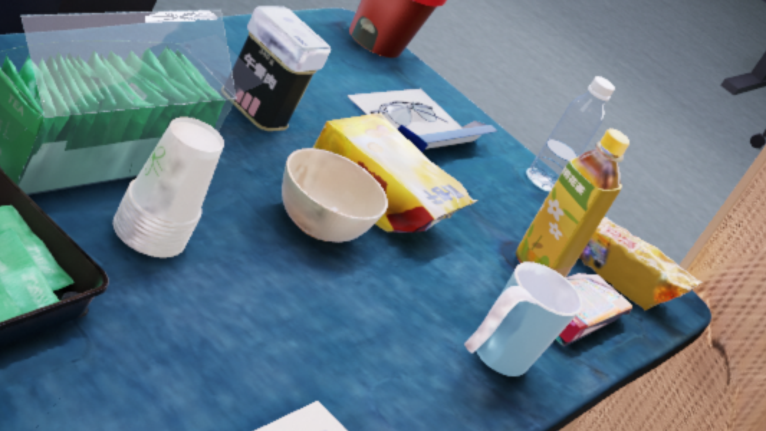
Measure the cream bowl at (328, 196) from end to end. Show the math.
Real size: about 11.0 cm
Opposite edges: (283, 174), (377, 221)
Size in pixels = sqrt((377 - 283)^2 + (221 - 174)^2) = 105 px
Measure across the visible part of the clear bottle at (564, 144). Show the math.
Real size: about 15.4 cm
Opposite edges: (538, 186), (598, 93)
Size in pixels = sqrt((598 - 538)^2 + (186 - 93)^2) = 111 px
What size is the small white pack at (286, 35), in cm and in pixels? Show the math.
Real size: about 10.2 cm
Opposite edges: (256, 8), (321, 67)
Size in pixels = sqrt((321 - 256)^2 + (67 - 8)^2) = 88 px
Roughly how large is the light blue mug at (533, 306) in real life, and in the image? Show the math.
Real size: about 12.0 cm
Opposite edges: (487, 364), (560, 274)
Size in pixels = sqrt((560 - 487)^2 + (364 - 274)^2) = 116 px
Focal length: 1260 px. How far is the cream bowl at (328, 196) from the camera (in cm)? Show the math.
Depth = focal length * real size / size in pixels = 1260 * 11.0 / 105 = 132.0 cm
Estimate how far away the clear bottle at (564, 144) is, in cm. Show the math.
Depth = focal length * real size / size in pixels = 1260 * 15.4 / 111 = 174.8 cm
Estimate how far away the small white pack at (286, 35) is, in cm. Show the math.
Depth = focal length * real size / size in pixels = 1260 * 10.2 / 88 = 146.0 cm
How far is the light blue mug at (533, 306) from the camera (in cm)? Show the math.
Depth = focal length * real size / size in pixels = 1260 * 12.0 / 116 = 130.3 cm
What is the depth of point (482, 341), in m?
1.247
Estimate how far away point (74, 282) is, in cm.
108.6
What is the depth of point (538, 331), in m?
1.269
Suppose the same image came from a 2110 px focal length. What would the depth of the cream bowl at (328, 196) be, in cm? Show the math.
Depth = focal length * real size / size in pixels = 2110 * 11.0 / 105 = 221.0 cm
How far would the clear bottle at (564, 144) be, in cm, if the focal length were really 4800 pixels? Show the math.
Depth = focal length * real size / size in pixels = 4800 * 15.4 / 111 = 665.9 cm
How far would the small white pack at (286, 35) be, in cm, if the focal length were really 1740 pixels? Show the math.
Depth = focal length * real size / size in pixels = 1740 * 10.2 / 88 = 201.7 cm
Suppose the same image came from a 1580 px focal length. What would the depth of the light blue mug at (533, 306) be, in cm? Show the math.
Depth = focal length * real size / size in pixels = 1580 * 12.0 / 116 = 163.4 cm
